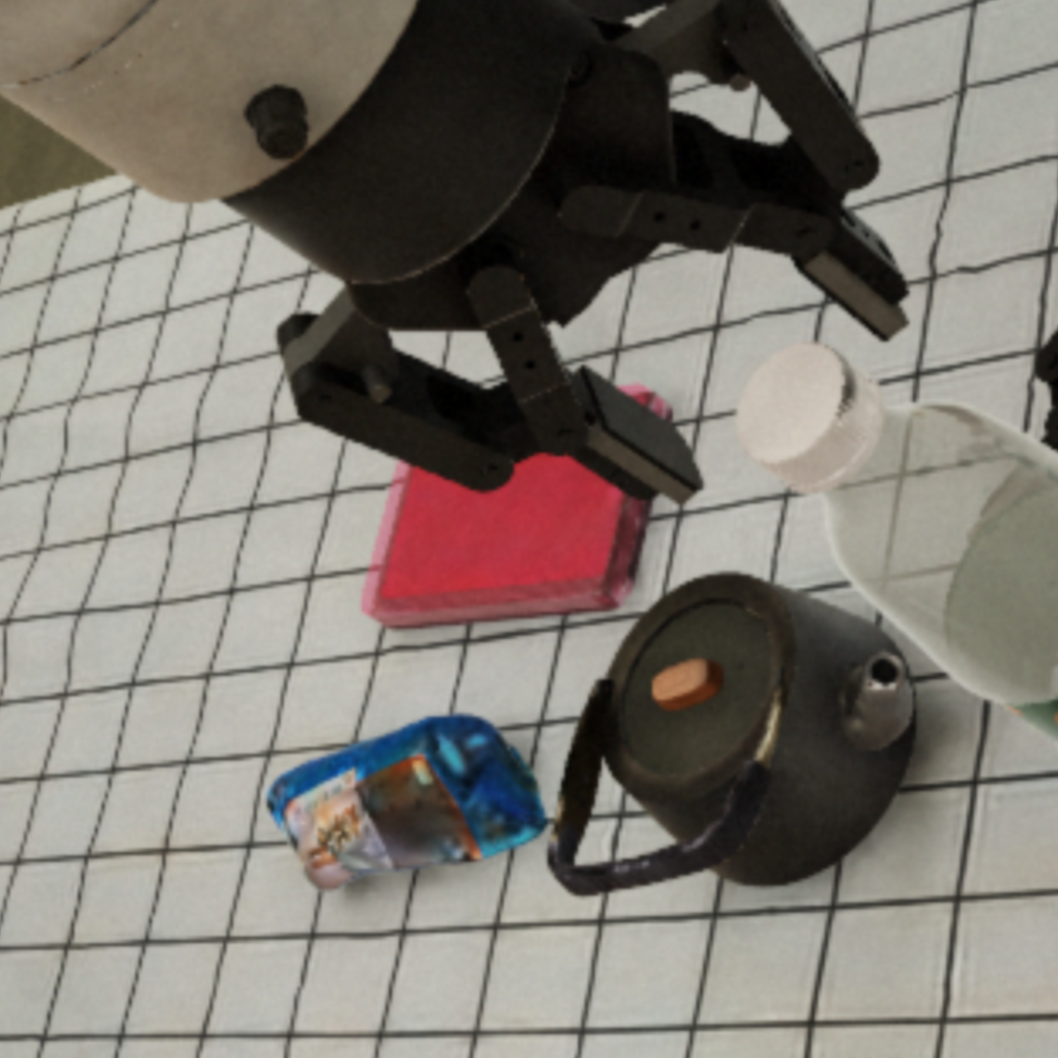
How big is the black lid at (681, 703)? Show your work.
Real size: about 6.0 cm
Edges: (632, 753), (763, 622)
Size in pixels = sqrt((763 - 632)^2 + (753 - 622)^2) = 185 px
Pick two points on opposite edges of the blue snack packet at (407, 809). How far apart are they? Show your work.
Real size: about 4.9 cm
Edges: (381, 737), (428, 865)
Size in pixels = sqrt((428 - 381)^2 + (865 - 737)^2) = 136 px
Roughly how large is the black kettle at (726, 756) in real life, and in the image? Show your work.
Real size: about 10.1 cm
Edges: (585, 709), (888, 810)
Size in pixels = sqrt((888 - 585)^2 + (810 - 709)^2) = 319 px
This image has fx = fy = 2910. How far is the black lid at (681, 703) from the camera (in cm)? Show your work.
Depth = focal length * real size / size in pixels = 2910 * 6.0 / 185 = 94.4 cm
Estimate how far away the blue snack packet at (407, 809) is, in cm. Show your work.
Depth = focal length * real size / size in pixels = 2910 * 4.9 / 136 = 104.8 cm
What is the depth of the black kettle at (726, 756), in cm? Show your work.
Depth = focal length * real size / size in pixels = 2910 * 10.1 / 319 = 92.1 cm
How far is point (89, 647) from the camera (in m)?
1.25
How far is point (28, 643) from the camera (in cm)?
127.4
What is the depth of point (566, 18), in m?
0.59
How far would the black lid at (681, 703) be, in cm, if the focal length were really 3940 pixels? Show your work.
Depth = focal length * real size / size in pixels = 3940 * 6.0 / 185 = 127.8 cm
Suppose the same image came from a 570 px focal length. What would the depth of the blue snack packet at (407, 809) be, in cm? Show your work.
Depth = focal length * real size / size in pixels = 570 * 4.9 / 136 = 20.5 cm
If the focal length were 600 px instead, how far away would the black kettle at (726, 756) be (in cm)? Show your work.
Depth = focal length * real size / size in pixels = 600 * 10.1 / 319 = 19.0 cm
